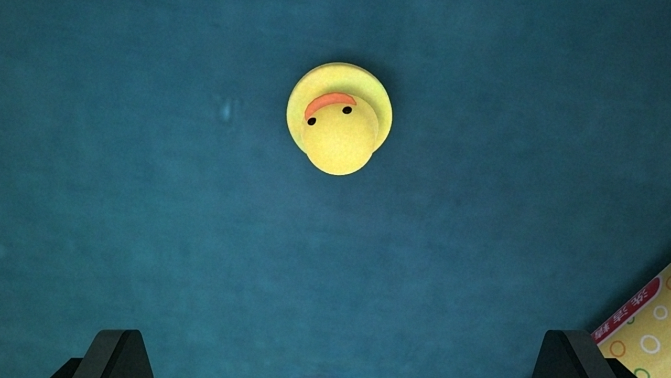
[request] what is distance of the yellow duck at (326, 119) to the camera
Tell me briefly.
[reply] About 19.1 cm from the camera.
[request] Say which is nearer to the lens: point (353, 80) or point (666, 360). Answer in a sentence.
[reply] It looks like point (353, 80) is nearer.
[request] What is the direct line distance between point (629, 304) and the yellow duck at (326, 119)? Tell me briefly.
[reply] Best guess: 24.0 cm.
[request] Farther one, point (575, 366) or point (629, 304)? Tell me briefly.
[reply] Farther: point (629, 304)
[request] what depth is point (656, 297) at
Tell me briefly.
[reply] Estimated at 28.2 cm.
